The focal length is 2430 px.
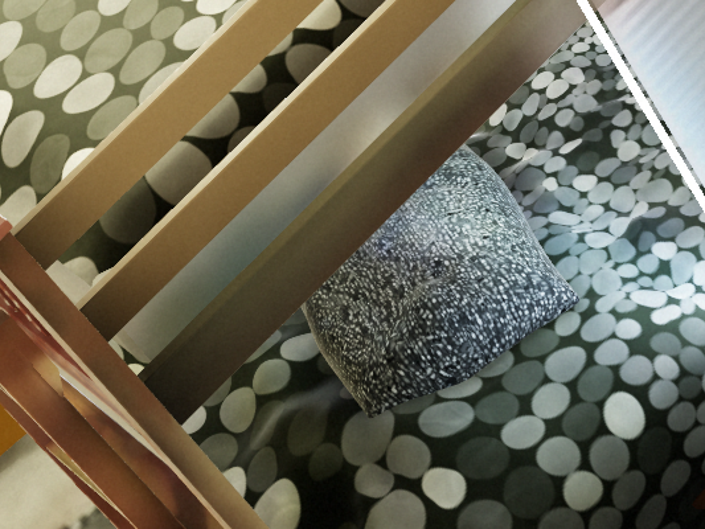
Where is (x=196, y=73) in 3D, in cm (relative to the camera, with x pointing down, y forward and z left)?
(-24.2, 308.2, 19.8)

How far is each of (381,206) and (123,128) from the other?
0.43 m

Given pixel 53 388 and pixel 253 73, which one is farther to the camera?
pixel 53 388

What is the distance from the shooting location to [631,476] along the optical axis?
12.398ft

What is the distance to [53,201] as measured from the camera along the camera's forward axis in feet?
9.95

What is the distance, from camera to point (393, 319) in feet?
12.97

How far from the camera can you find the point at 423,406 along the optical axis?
3888mm

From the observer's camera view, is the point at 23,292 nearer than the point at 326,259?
Yes

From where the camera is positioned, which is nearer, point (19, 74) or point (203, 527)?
point (19, 74)

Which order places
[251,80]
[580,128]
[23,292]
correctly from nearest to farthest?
[23,292]
[251,80]
[580,128]

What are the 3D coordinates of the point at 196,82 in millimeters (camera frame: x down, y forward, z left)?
(-231, 3087, 198)

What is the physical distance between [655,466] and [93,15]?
1.12 meters

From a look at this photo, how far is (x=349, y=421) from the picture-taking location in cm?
395.7

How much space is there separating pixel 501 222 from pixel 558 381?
0.32 metres

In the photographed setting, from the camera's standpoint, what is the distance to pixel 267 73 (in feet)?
10.67

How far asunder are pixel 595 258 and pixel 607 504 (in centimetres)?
44.3

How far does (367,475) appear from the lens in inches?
153.43

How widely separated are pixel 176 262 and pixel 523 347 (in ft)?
3.00

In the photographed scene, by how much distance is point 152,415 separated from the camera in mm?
3221

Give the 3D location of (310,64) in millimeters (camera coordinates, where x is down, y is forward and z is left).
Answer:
(-268, 3253, 57)

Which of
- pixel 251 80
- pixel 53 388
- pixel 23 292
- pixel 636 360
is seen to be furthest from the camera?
pixel 636 360

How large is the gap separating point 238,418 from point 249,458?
129 mm

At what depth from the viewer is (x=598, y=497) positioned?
3762 mm
